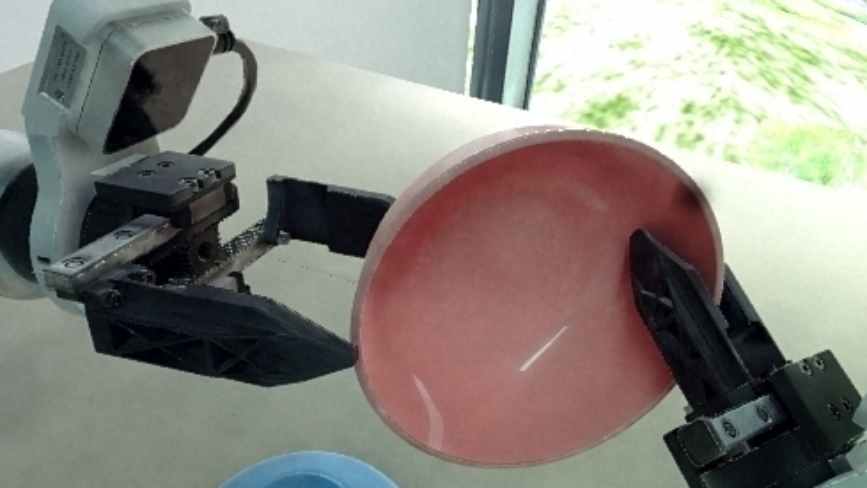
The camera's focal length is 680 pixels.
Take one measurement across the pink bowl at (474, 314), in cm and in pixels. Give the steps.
Real size ≈ 13.1 cm
Opposite edges: (444, 461), (618, 134)
Apparent size = sqrt((618 - 444)^2 + (461 - 134)^2) = 370 px
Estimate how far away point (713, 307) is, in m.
0.244
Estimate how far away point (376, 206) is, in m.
0.270
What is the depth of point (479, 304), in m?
0.282
